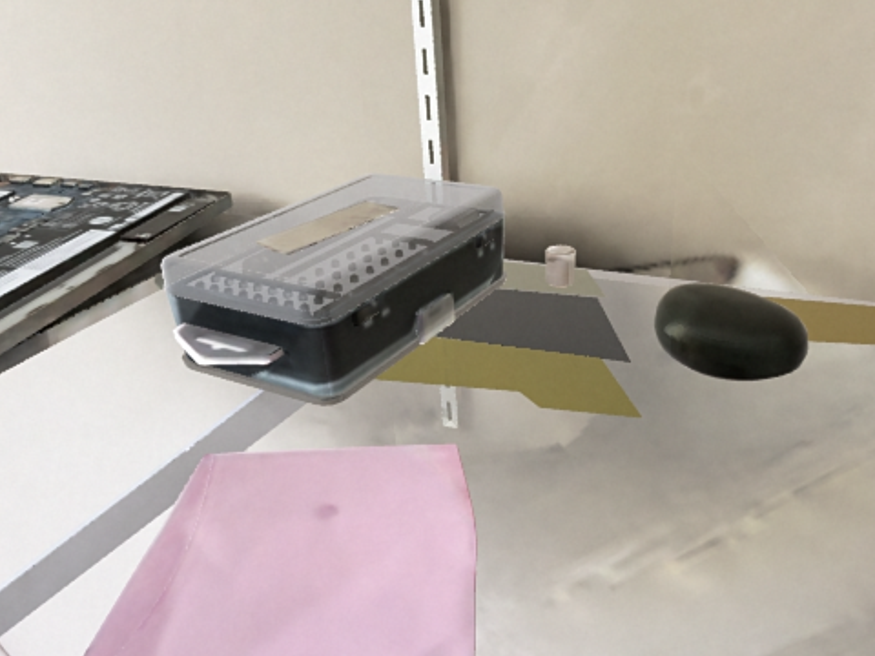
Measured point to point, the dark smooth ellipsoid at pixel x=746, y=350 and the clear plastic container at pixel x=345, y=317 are 164 millimeters apart.
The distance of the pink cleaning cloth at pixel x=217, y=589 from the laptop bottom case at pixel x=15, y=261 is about 293 millimeters.
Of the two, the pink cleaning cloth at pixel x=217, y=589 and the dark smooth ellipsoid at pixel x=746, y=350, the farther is the dark smooth ellipsoid.
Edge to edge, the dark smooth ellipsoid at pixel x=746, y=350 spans 67 millimeters.
